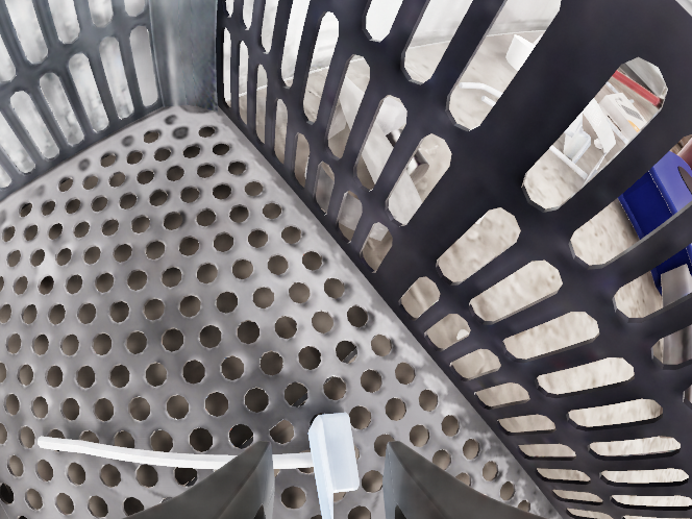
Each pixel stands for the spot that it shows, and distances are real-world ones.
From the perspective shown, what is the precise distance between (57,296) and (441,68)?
0.15 meters

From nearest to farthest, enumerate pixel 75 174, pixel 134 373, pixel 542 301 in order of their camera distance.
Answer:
pixel 542 301 < pixel 134 373 < pixel 75 174

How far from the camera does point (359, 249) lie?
0.456ft

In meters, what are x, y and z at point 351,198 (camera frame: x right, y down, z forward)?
(0.002, -0.025, 0.148)

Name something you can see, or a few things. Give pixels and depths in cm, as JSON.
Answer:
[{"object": "black plastic crate", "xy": [188, 55], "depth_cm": 13.6}, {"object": "metal wall hook", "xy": [342, 472], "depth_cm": 9.9}]

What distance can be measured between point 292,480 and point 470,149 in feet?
0.38

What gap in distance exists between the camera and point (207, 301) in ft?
0.42

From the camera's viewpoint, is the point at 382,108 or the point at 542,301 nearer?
the point at 542,301

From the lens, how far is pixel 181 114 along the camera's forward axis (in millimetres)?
162

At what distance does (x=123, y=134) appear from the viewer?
0.15m

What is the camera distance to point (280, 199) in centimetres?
15.3

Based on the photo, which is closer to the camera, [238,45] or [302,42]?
[302,42]

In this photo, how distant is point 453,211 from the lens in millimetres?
90

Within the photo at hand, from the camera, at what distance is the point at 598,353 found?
7.2cm

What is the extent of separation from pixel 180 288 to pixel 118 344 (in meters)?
0.03

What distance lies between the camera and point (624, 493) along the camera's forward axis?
7.8 cm

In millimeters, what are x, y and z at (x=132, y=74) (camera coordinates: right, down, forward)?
(-99, -87, 130)

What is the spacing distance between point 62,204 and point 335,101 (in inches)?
5.14
